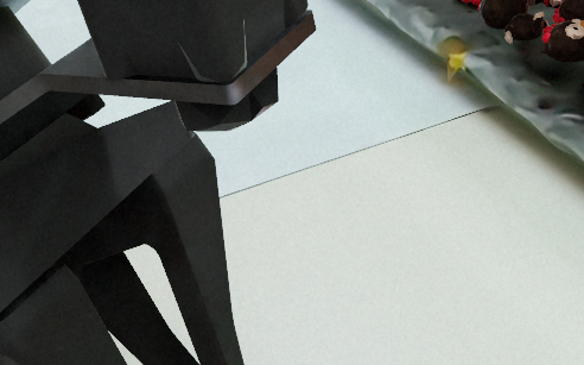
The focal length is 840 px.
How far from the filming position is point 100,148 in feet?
0.587

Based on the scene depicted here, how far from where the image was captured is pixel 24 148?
0.535 ft

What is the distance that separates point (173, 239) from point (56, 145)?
3.5 cm

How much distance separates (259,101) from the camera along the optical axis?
0.128m

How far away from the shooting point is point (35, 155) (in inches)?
6.55

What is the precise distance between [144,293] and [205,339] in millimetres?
32

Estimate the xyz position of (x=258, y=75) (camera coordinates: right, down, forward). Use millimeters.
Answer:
(-5, -16, 121)

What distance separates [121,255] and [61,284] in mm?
70

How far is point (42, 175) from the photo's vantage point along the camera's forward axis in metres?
0.167

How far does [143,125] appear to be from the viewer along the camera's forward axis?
187 mm

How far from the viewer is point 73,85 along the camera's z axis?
0.133 meters

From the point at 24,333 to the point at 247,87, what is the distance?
0.069m

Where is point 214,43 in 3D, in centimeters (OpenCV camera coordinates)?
(-1.1, -1.9, 11.3)

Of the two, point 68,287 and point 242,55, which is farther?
point 68,287

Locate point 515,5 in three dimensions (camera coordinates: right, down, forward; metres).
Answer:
(0.107, -0.085, 0.400)

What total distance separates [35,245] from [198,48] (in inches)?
2.64

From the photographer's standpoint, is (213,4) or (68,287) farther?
(68,287)

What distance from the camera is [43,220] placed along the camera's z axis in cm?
16.4

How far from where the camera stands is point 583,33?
377 millimetres

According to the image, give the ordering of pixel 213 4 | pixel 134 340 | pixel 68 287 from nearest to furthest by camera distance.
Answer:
1. pixel 213 4
2. pixel 68 287
3. pixel 134 340

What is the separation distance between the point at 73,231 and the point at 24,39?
46mm

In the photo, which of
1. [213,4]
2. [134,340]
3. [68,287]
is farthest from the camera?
[134,340]
